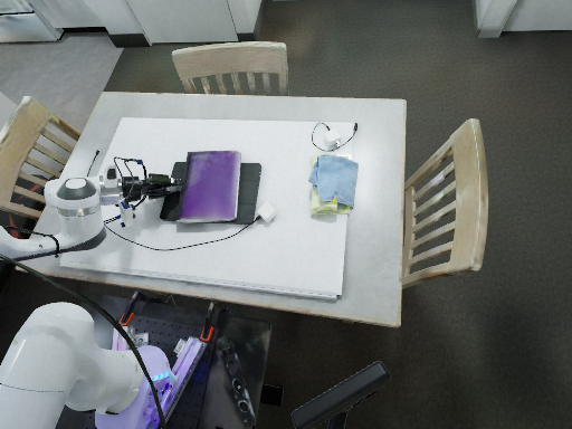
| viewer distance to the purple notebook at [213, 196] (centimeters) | 102.9 |
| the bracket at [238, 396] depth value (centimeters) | 83.6 |
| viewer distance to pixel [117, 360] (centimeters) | 67.2 |
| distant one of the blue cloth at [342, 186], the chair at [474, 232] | blue cloth |
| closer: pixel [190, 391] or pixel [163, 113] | pixel [190, 391] |
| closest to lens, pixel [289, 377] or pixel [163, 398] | pixel [163, 398] |
